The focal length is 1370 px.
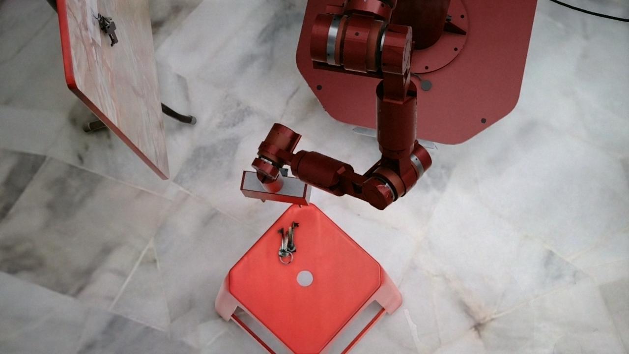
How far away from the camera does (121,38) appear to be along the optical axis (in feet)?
9.788

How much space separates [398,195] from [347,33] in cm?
39.1

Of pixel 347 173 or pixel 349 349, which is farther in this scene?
pixel 349 349

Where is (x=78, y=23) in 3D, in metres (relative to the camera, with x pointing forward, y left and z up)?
(2.585, 0.445, 0.288)

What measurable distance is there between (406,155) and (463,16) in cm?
97.3

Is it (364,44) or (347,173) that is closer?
(364,44)

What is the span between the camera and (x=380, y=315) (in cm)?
337.7

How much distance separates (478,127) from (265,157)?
783 mm

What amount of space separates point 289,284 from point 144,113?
0.511 m

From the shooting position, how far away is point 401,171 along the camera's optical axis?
258.0 cm

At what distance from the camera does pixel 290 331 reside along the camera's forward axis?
306.0 cm

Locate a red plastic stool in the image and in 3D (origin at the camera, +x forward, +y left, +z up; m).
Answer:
(289, 306), at (3.071, 0.056, -0.290)

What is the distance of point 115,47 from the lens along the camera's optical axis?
2.898 meters

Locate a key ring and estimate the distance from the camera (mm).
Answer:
(284, 250), 3092 mm

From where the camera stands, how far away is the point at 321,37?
7.740ft

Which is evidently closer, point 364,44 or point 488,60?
point 364,44

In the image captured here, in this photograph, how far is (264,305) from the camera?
3.073 metres

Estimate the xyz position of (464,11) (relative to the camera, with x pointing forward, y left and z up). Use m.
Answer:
(3.415, -0.374, 0.411)

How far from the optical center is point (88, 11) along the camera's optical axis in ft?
8.828
